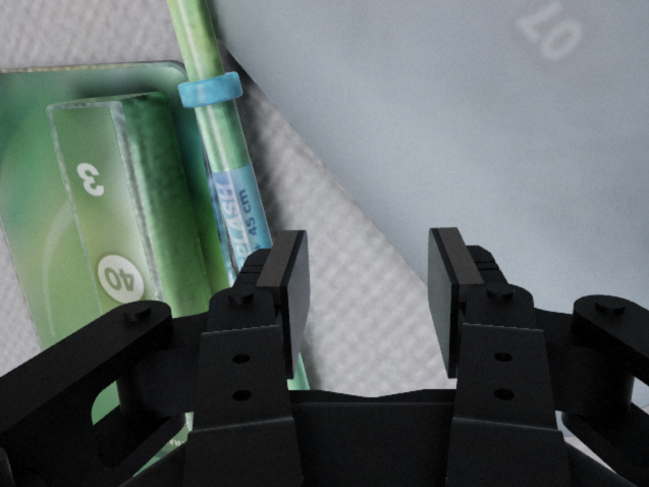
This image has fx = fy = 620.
Question: Which has the larger depth value, the spot at pixel (317, 69) or the spot at pixel (634, 449)?
Answer: the spot at pixel (317, 69)

Question: Which one is more in the foreground, the spot at pixel (90, 57) or the spot at pixel (79, 319)?
Answer: the spot at pixel (90, 57)

Question: depth from camera for the spot at pixel (142, 163)
Answer: 32.8 cm

Question: Does the gap between the lens and the spot at pixel (13, 242) exceed 26 cm?
Answer: yes

Question: Length of the straight line joining the spot at pixel (142, 163) and the spot at pixel (634, 449)?
Answer: 28.0 cm

